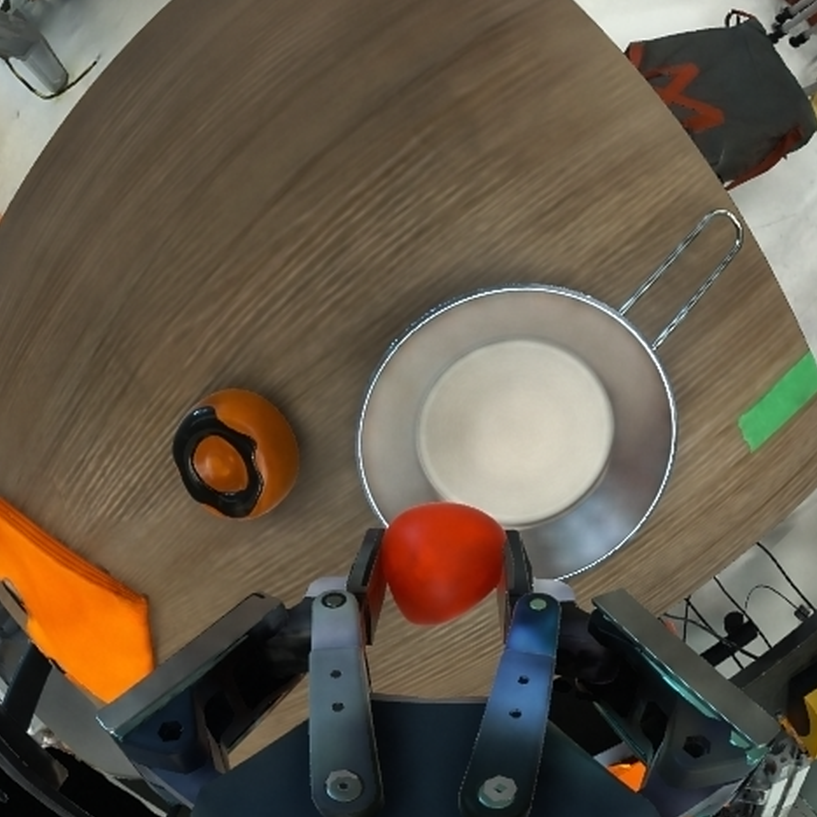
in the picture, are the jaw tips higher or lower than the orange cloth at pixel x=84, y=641 higher
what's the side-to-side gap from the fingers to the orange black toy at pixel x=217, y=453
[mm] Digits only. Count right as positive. -103
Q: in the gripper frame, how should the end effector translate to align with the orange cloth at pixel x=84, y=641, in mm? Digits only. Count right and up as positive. [-272, -145]
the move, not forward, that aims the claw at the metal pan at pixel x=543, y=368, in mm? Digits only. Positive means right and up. [42, 53]
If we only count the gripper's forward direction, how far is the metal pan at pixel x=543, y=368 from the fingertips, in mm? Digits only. 59
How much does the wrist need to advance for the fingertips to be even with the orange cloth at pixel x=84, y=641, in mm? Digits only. 39
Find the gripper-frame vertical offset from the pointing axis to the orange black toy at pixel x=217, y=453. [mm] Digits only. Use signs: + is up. 19
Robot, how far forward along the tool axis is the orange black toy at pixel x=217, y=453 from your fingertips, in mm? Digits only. 38
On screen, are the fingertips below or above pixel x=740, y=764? above
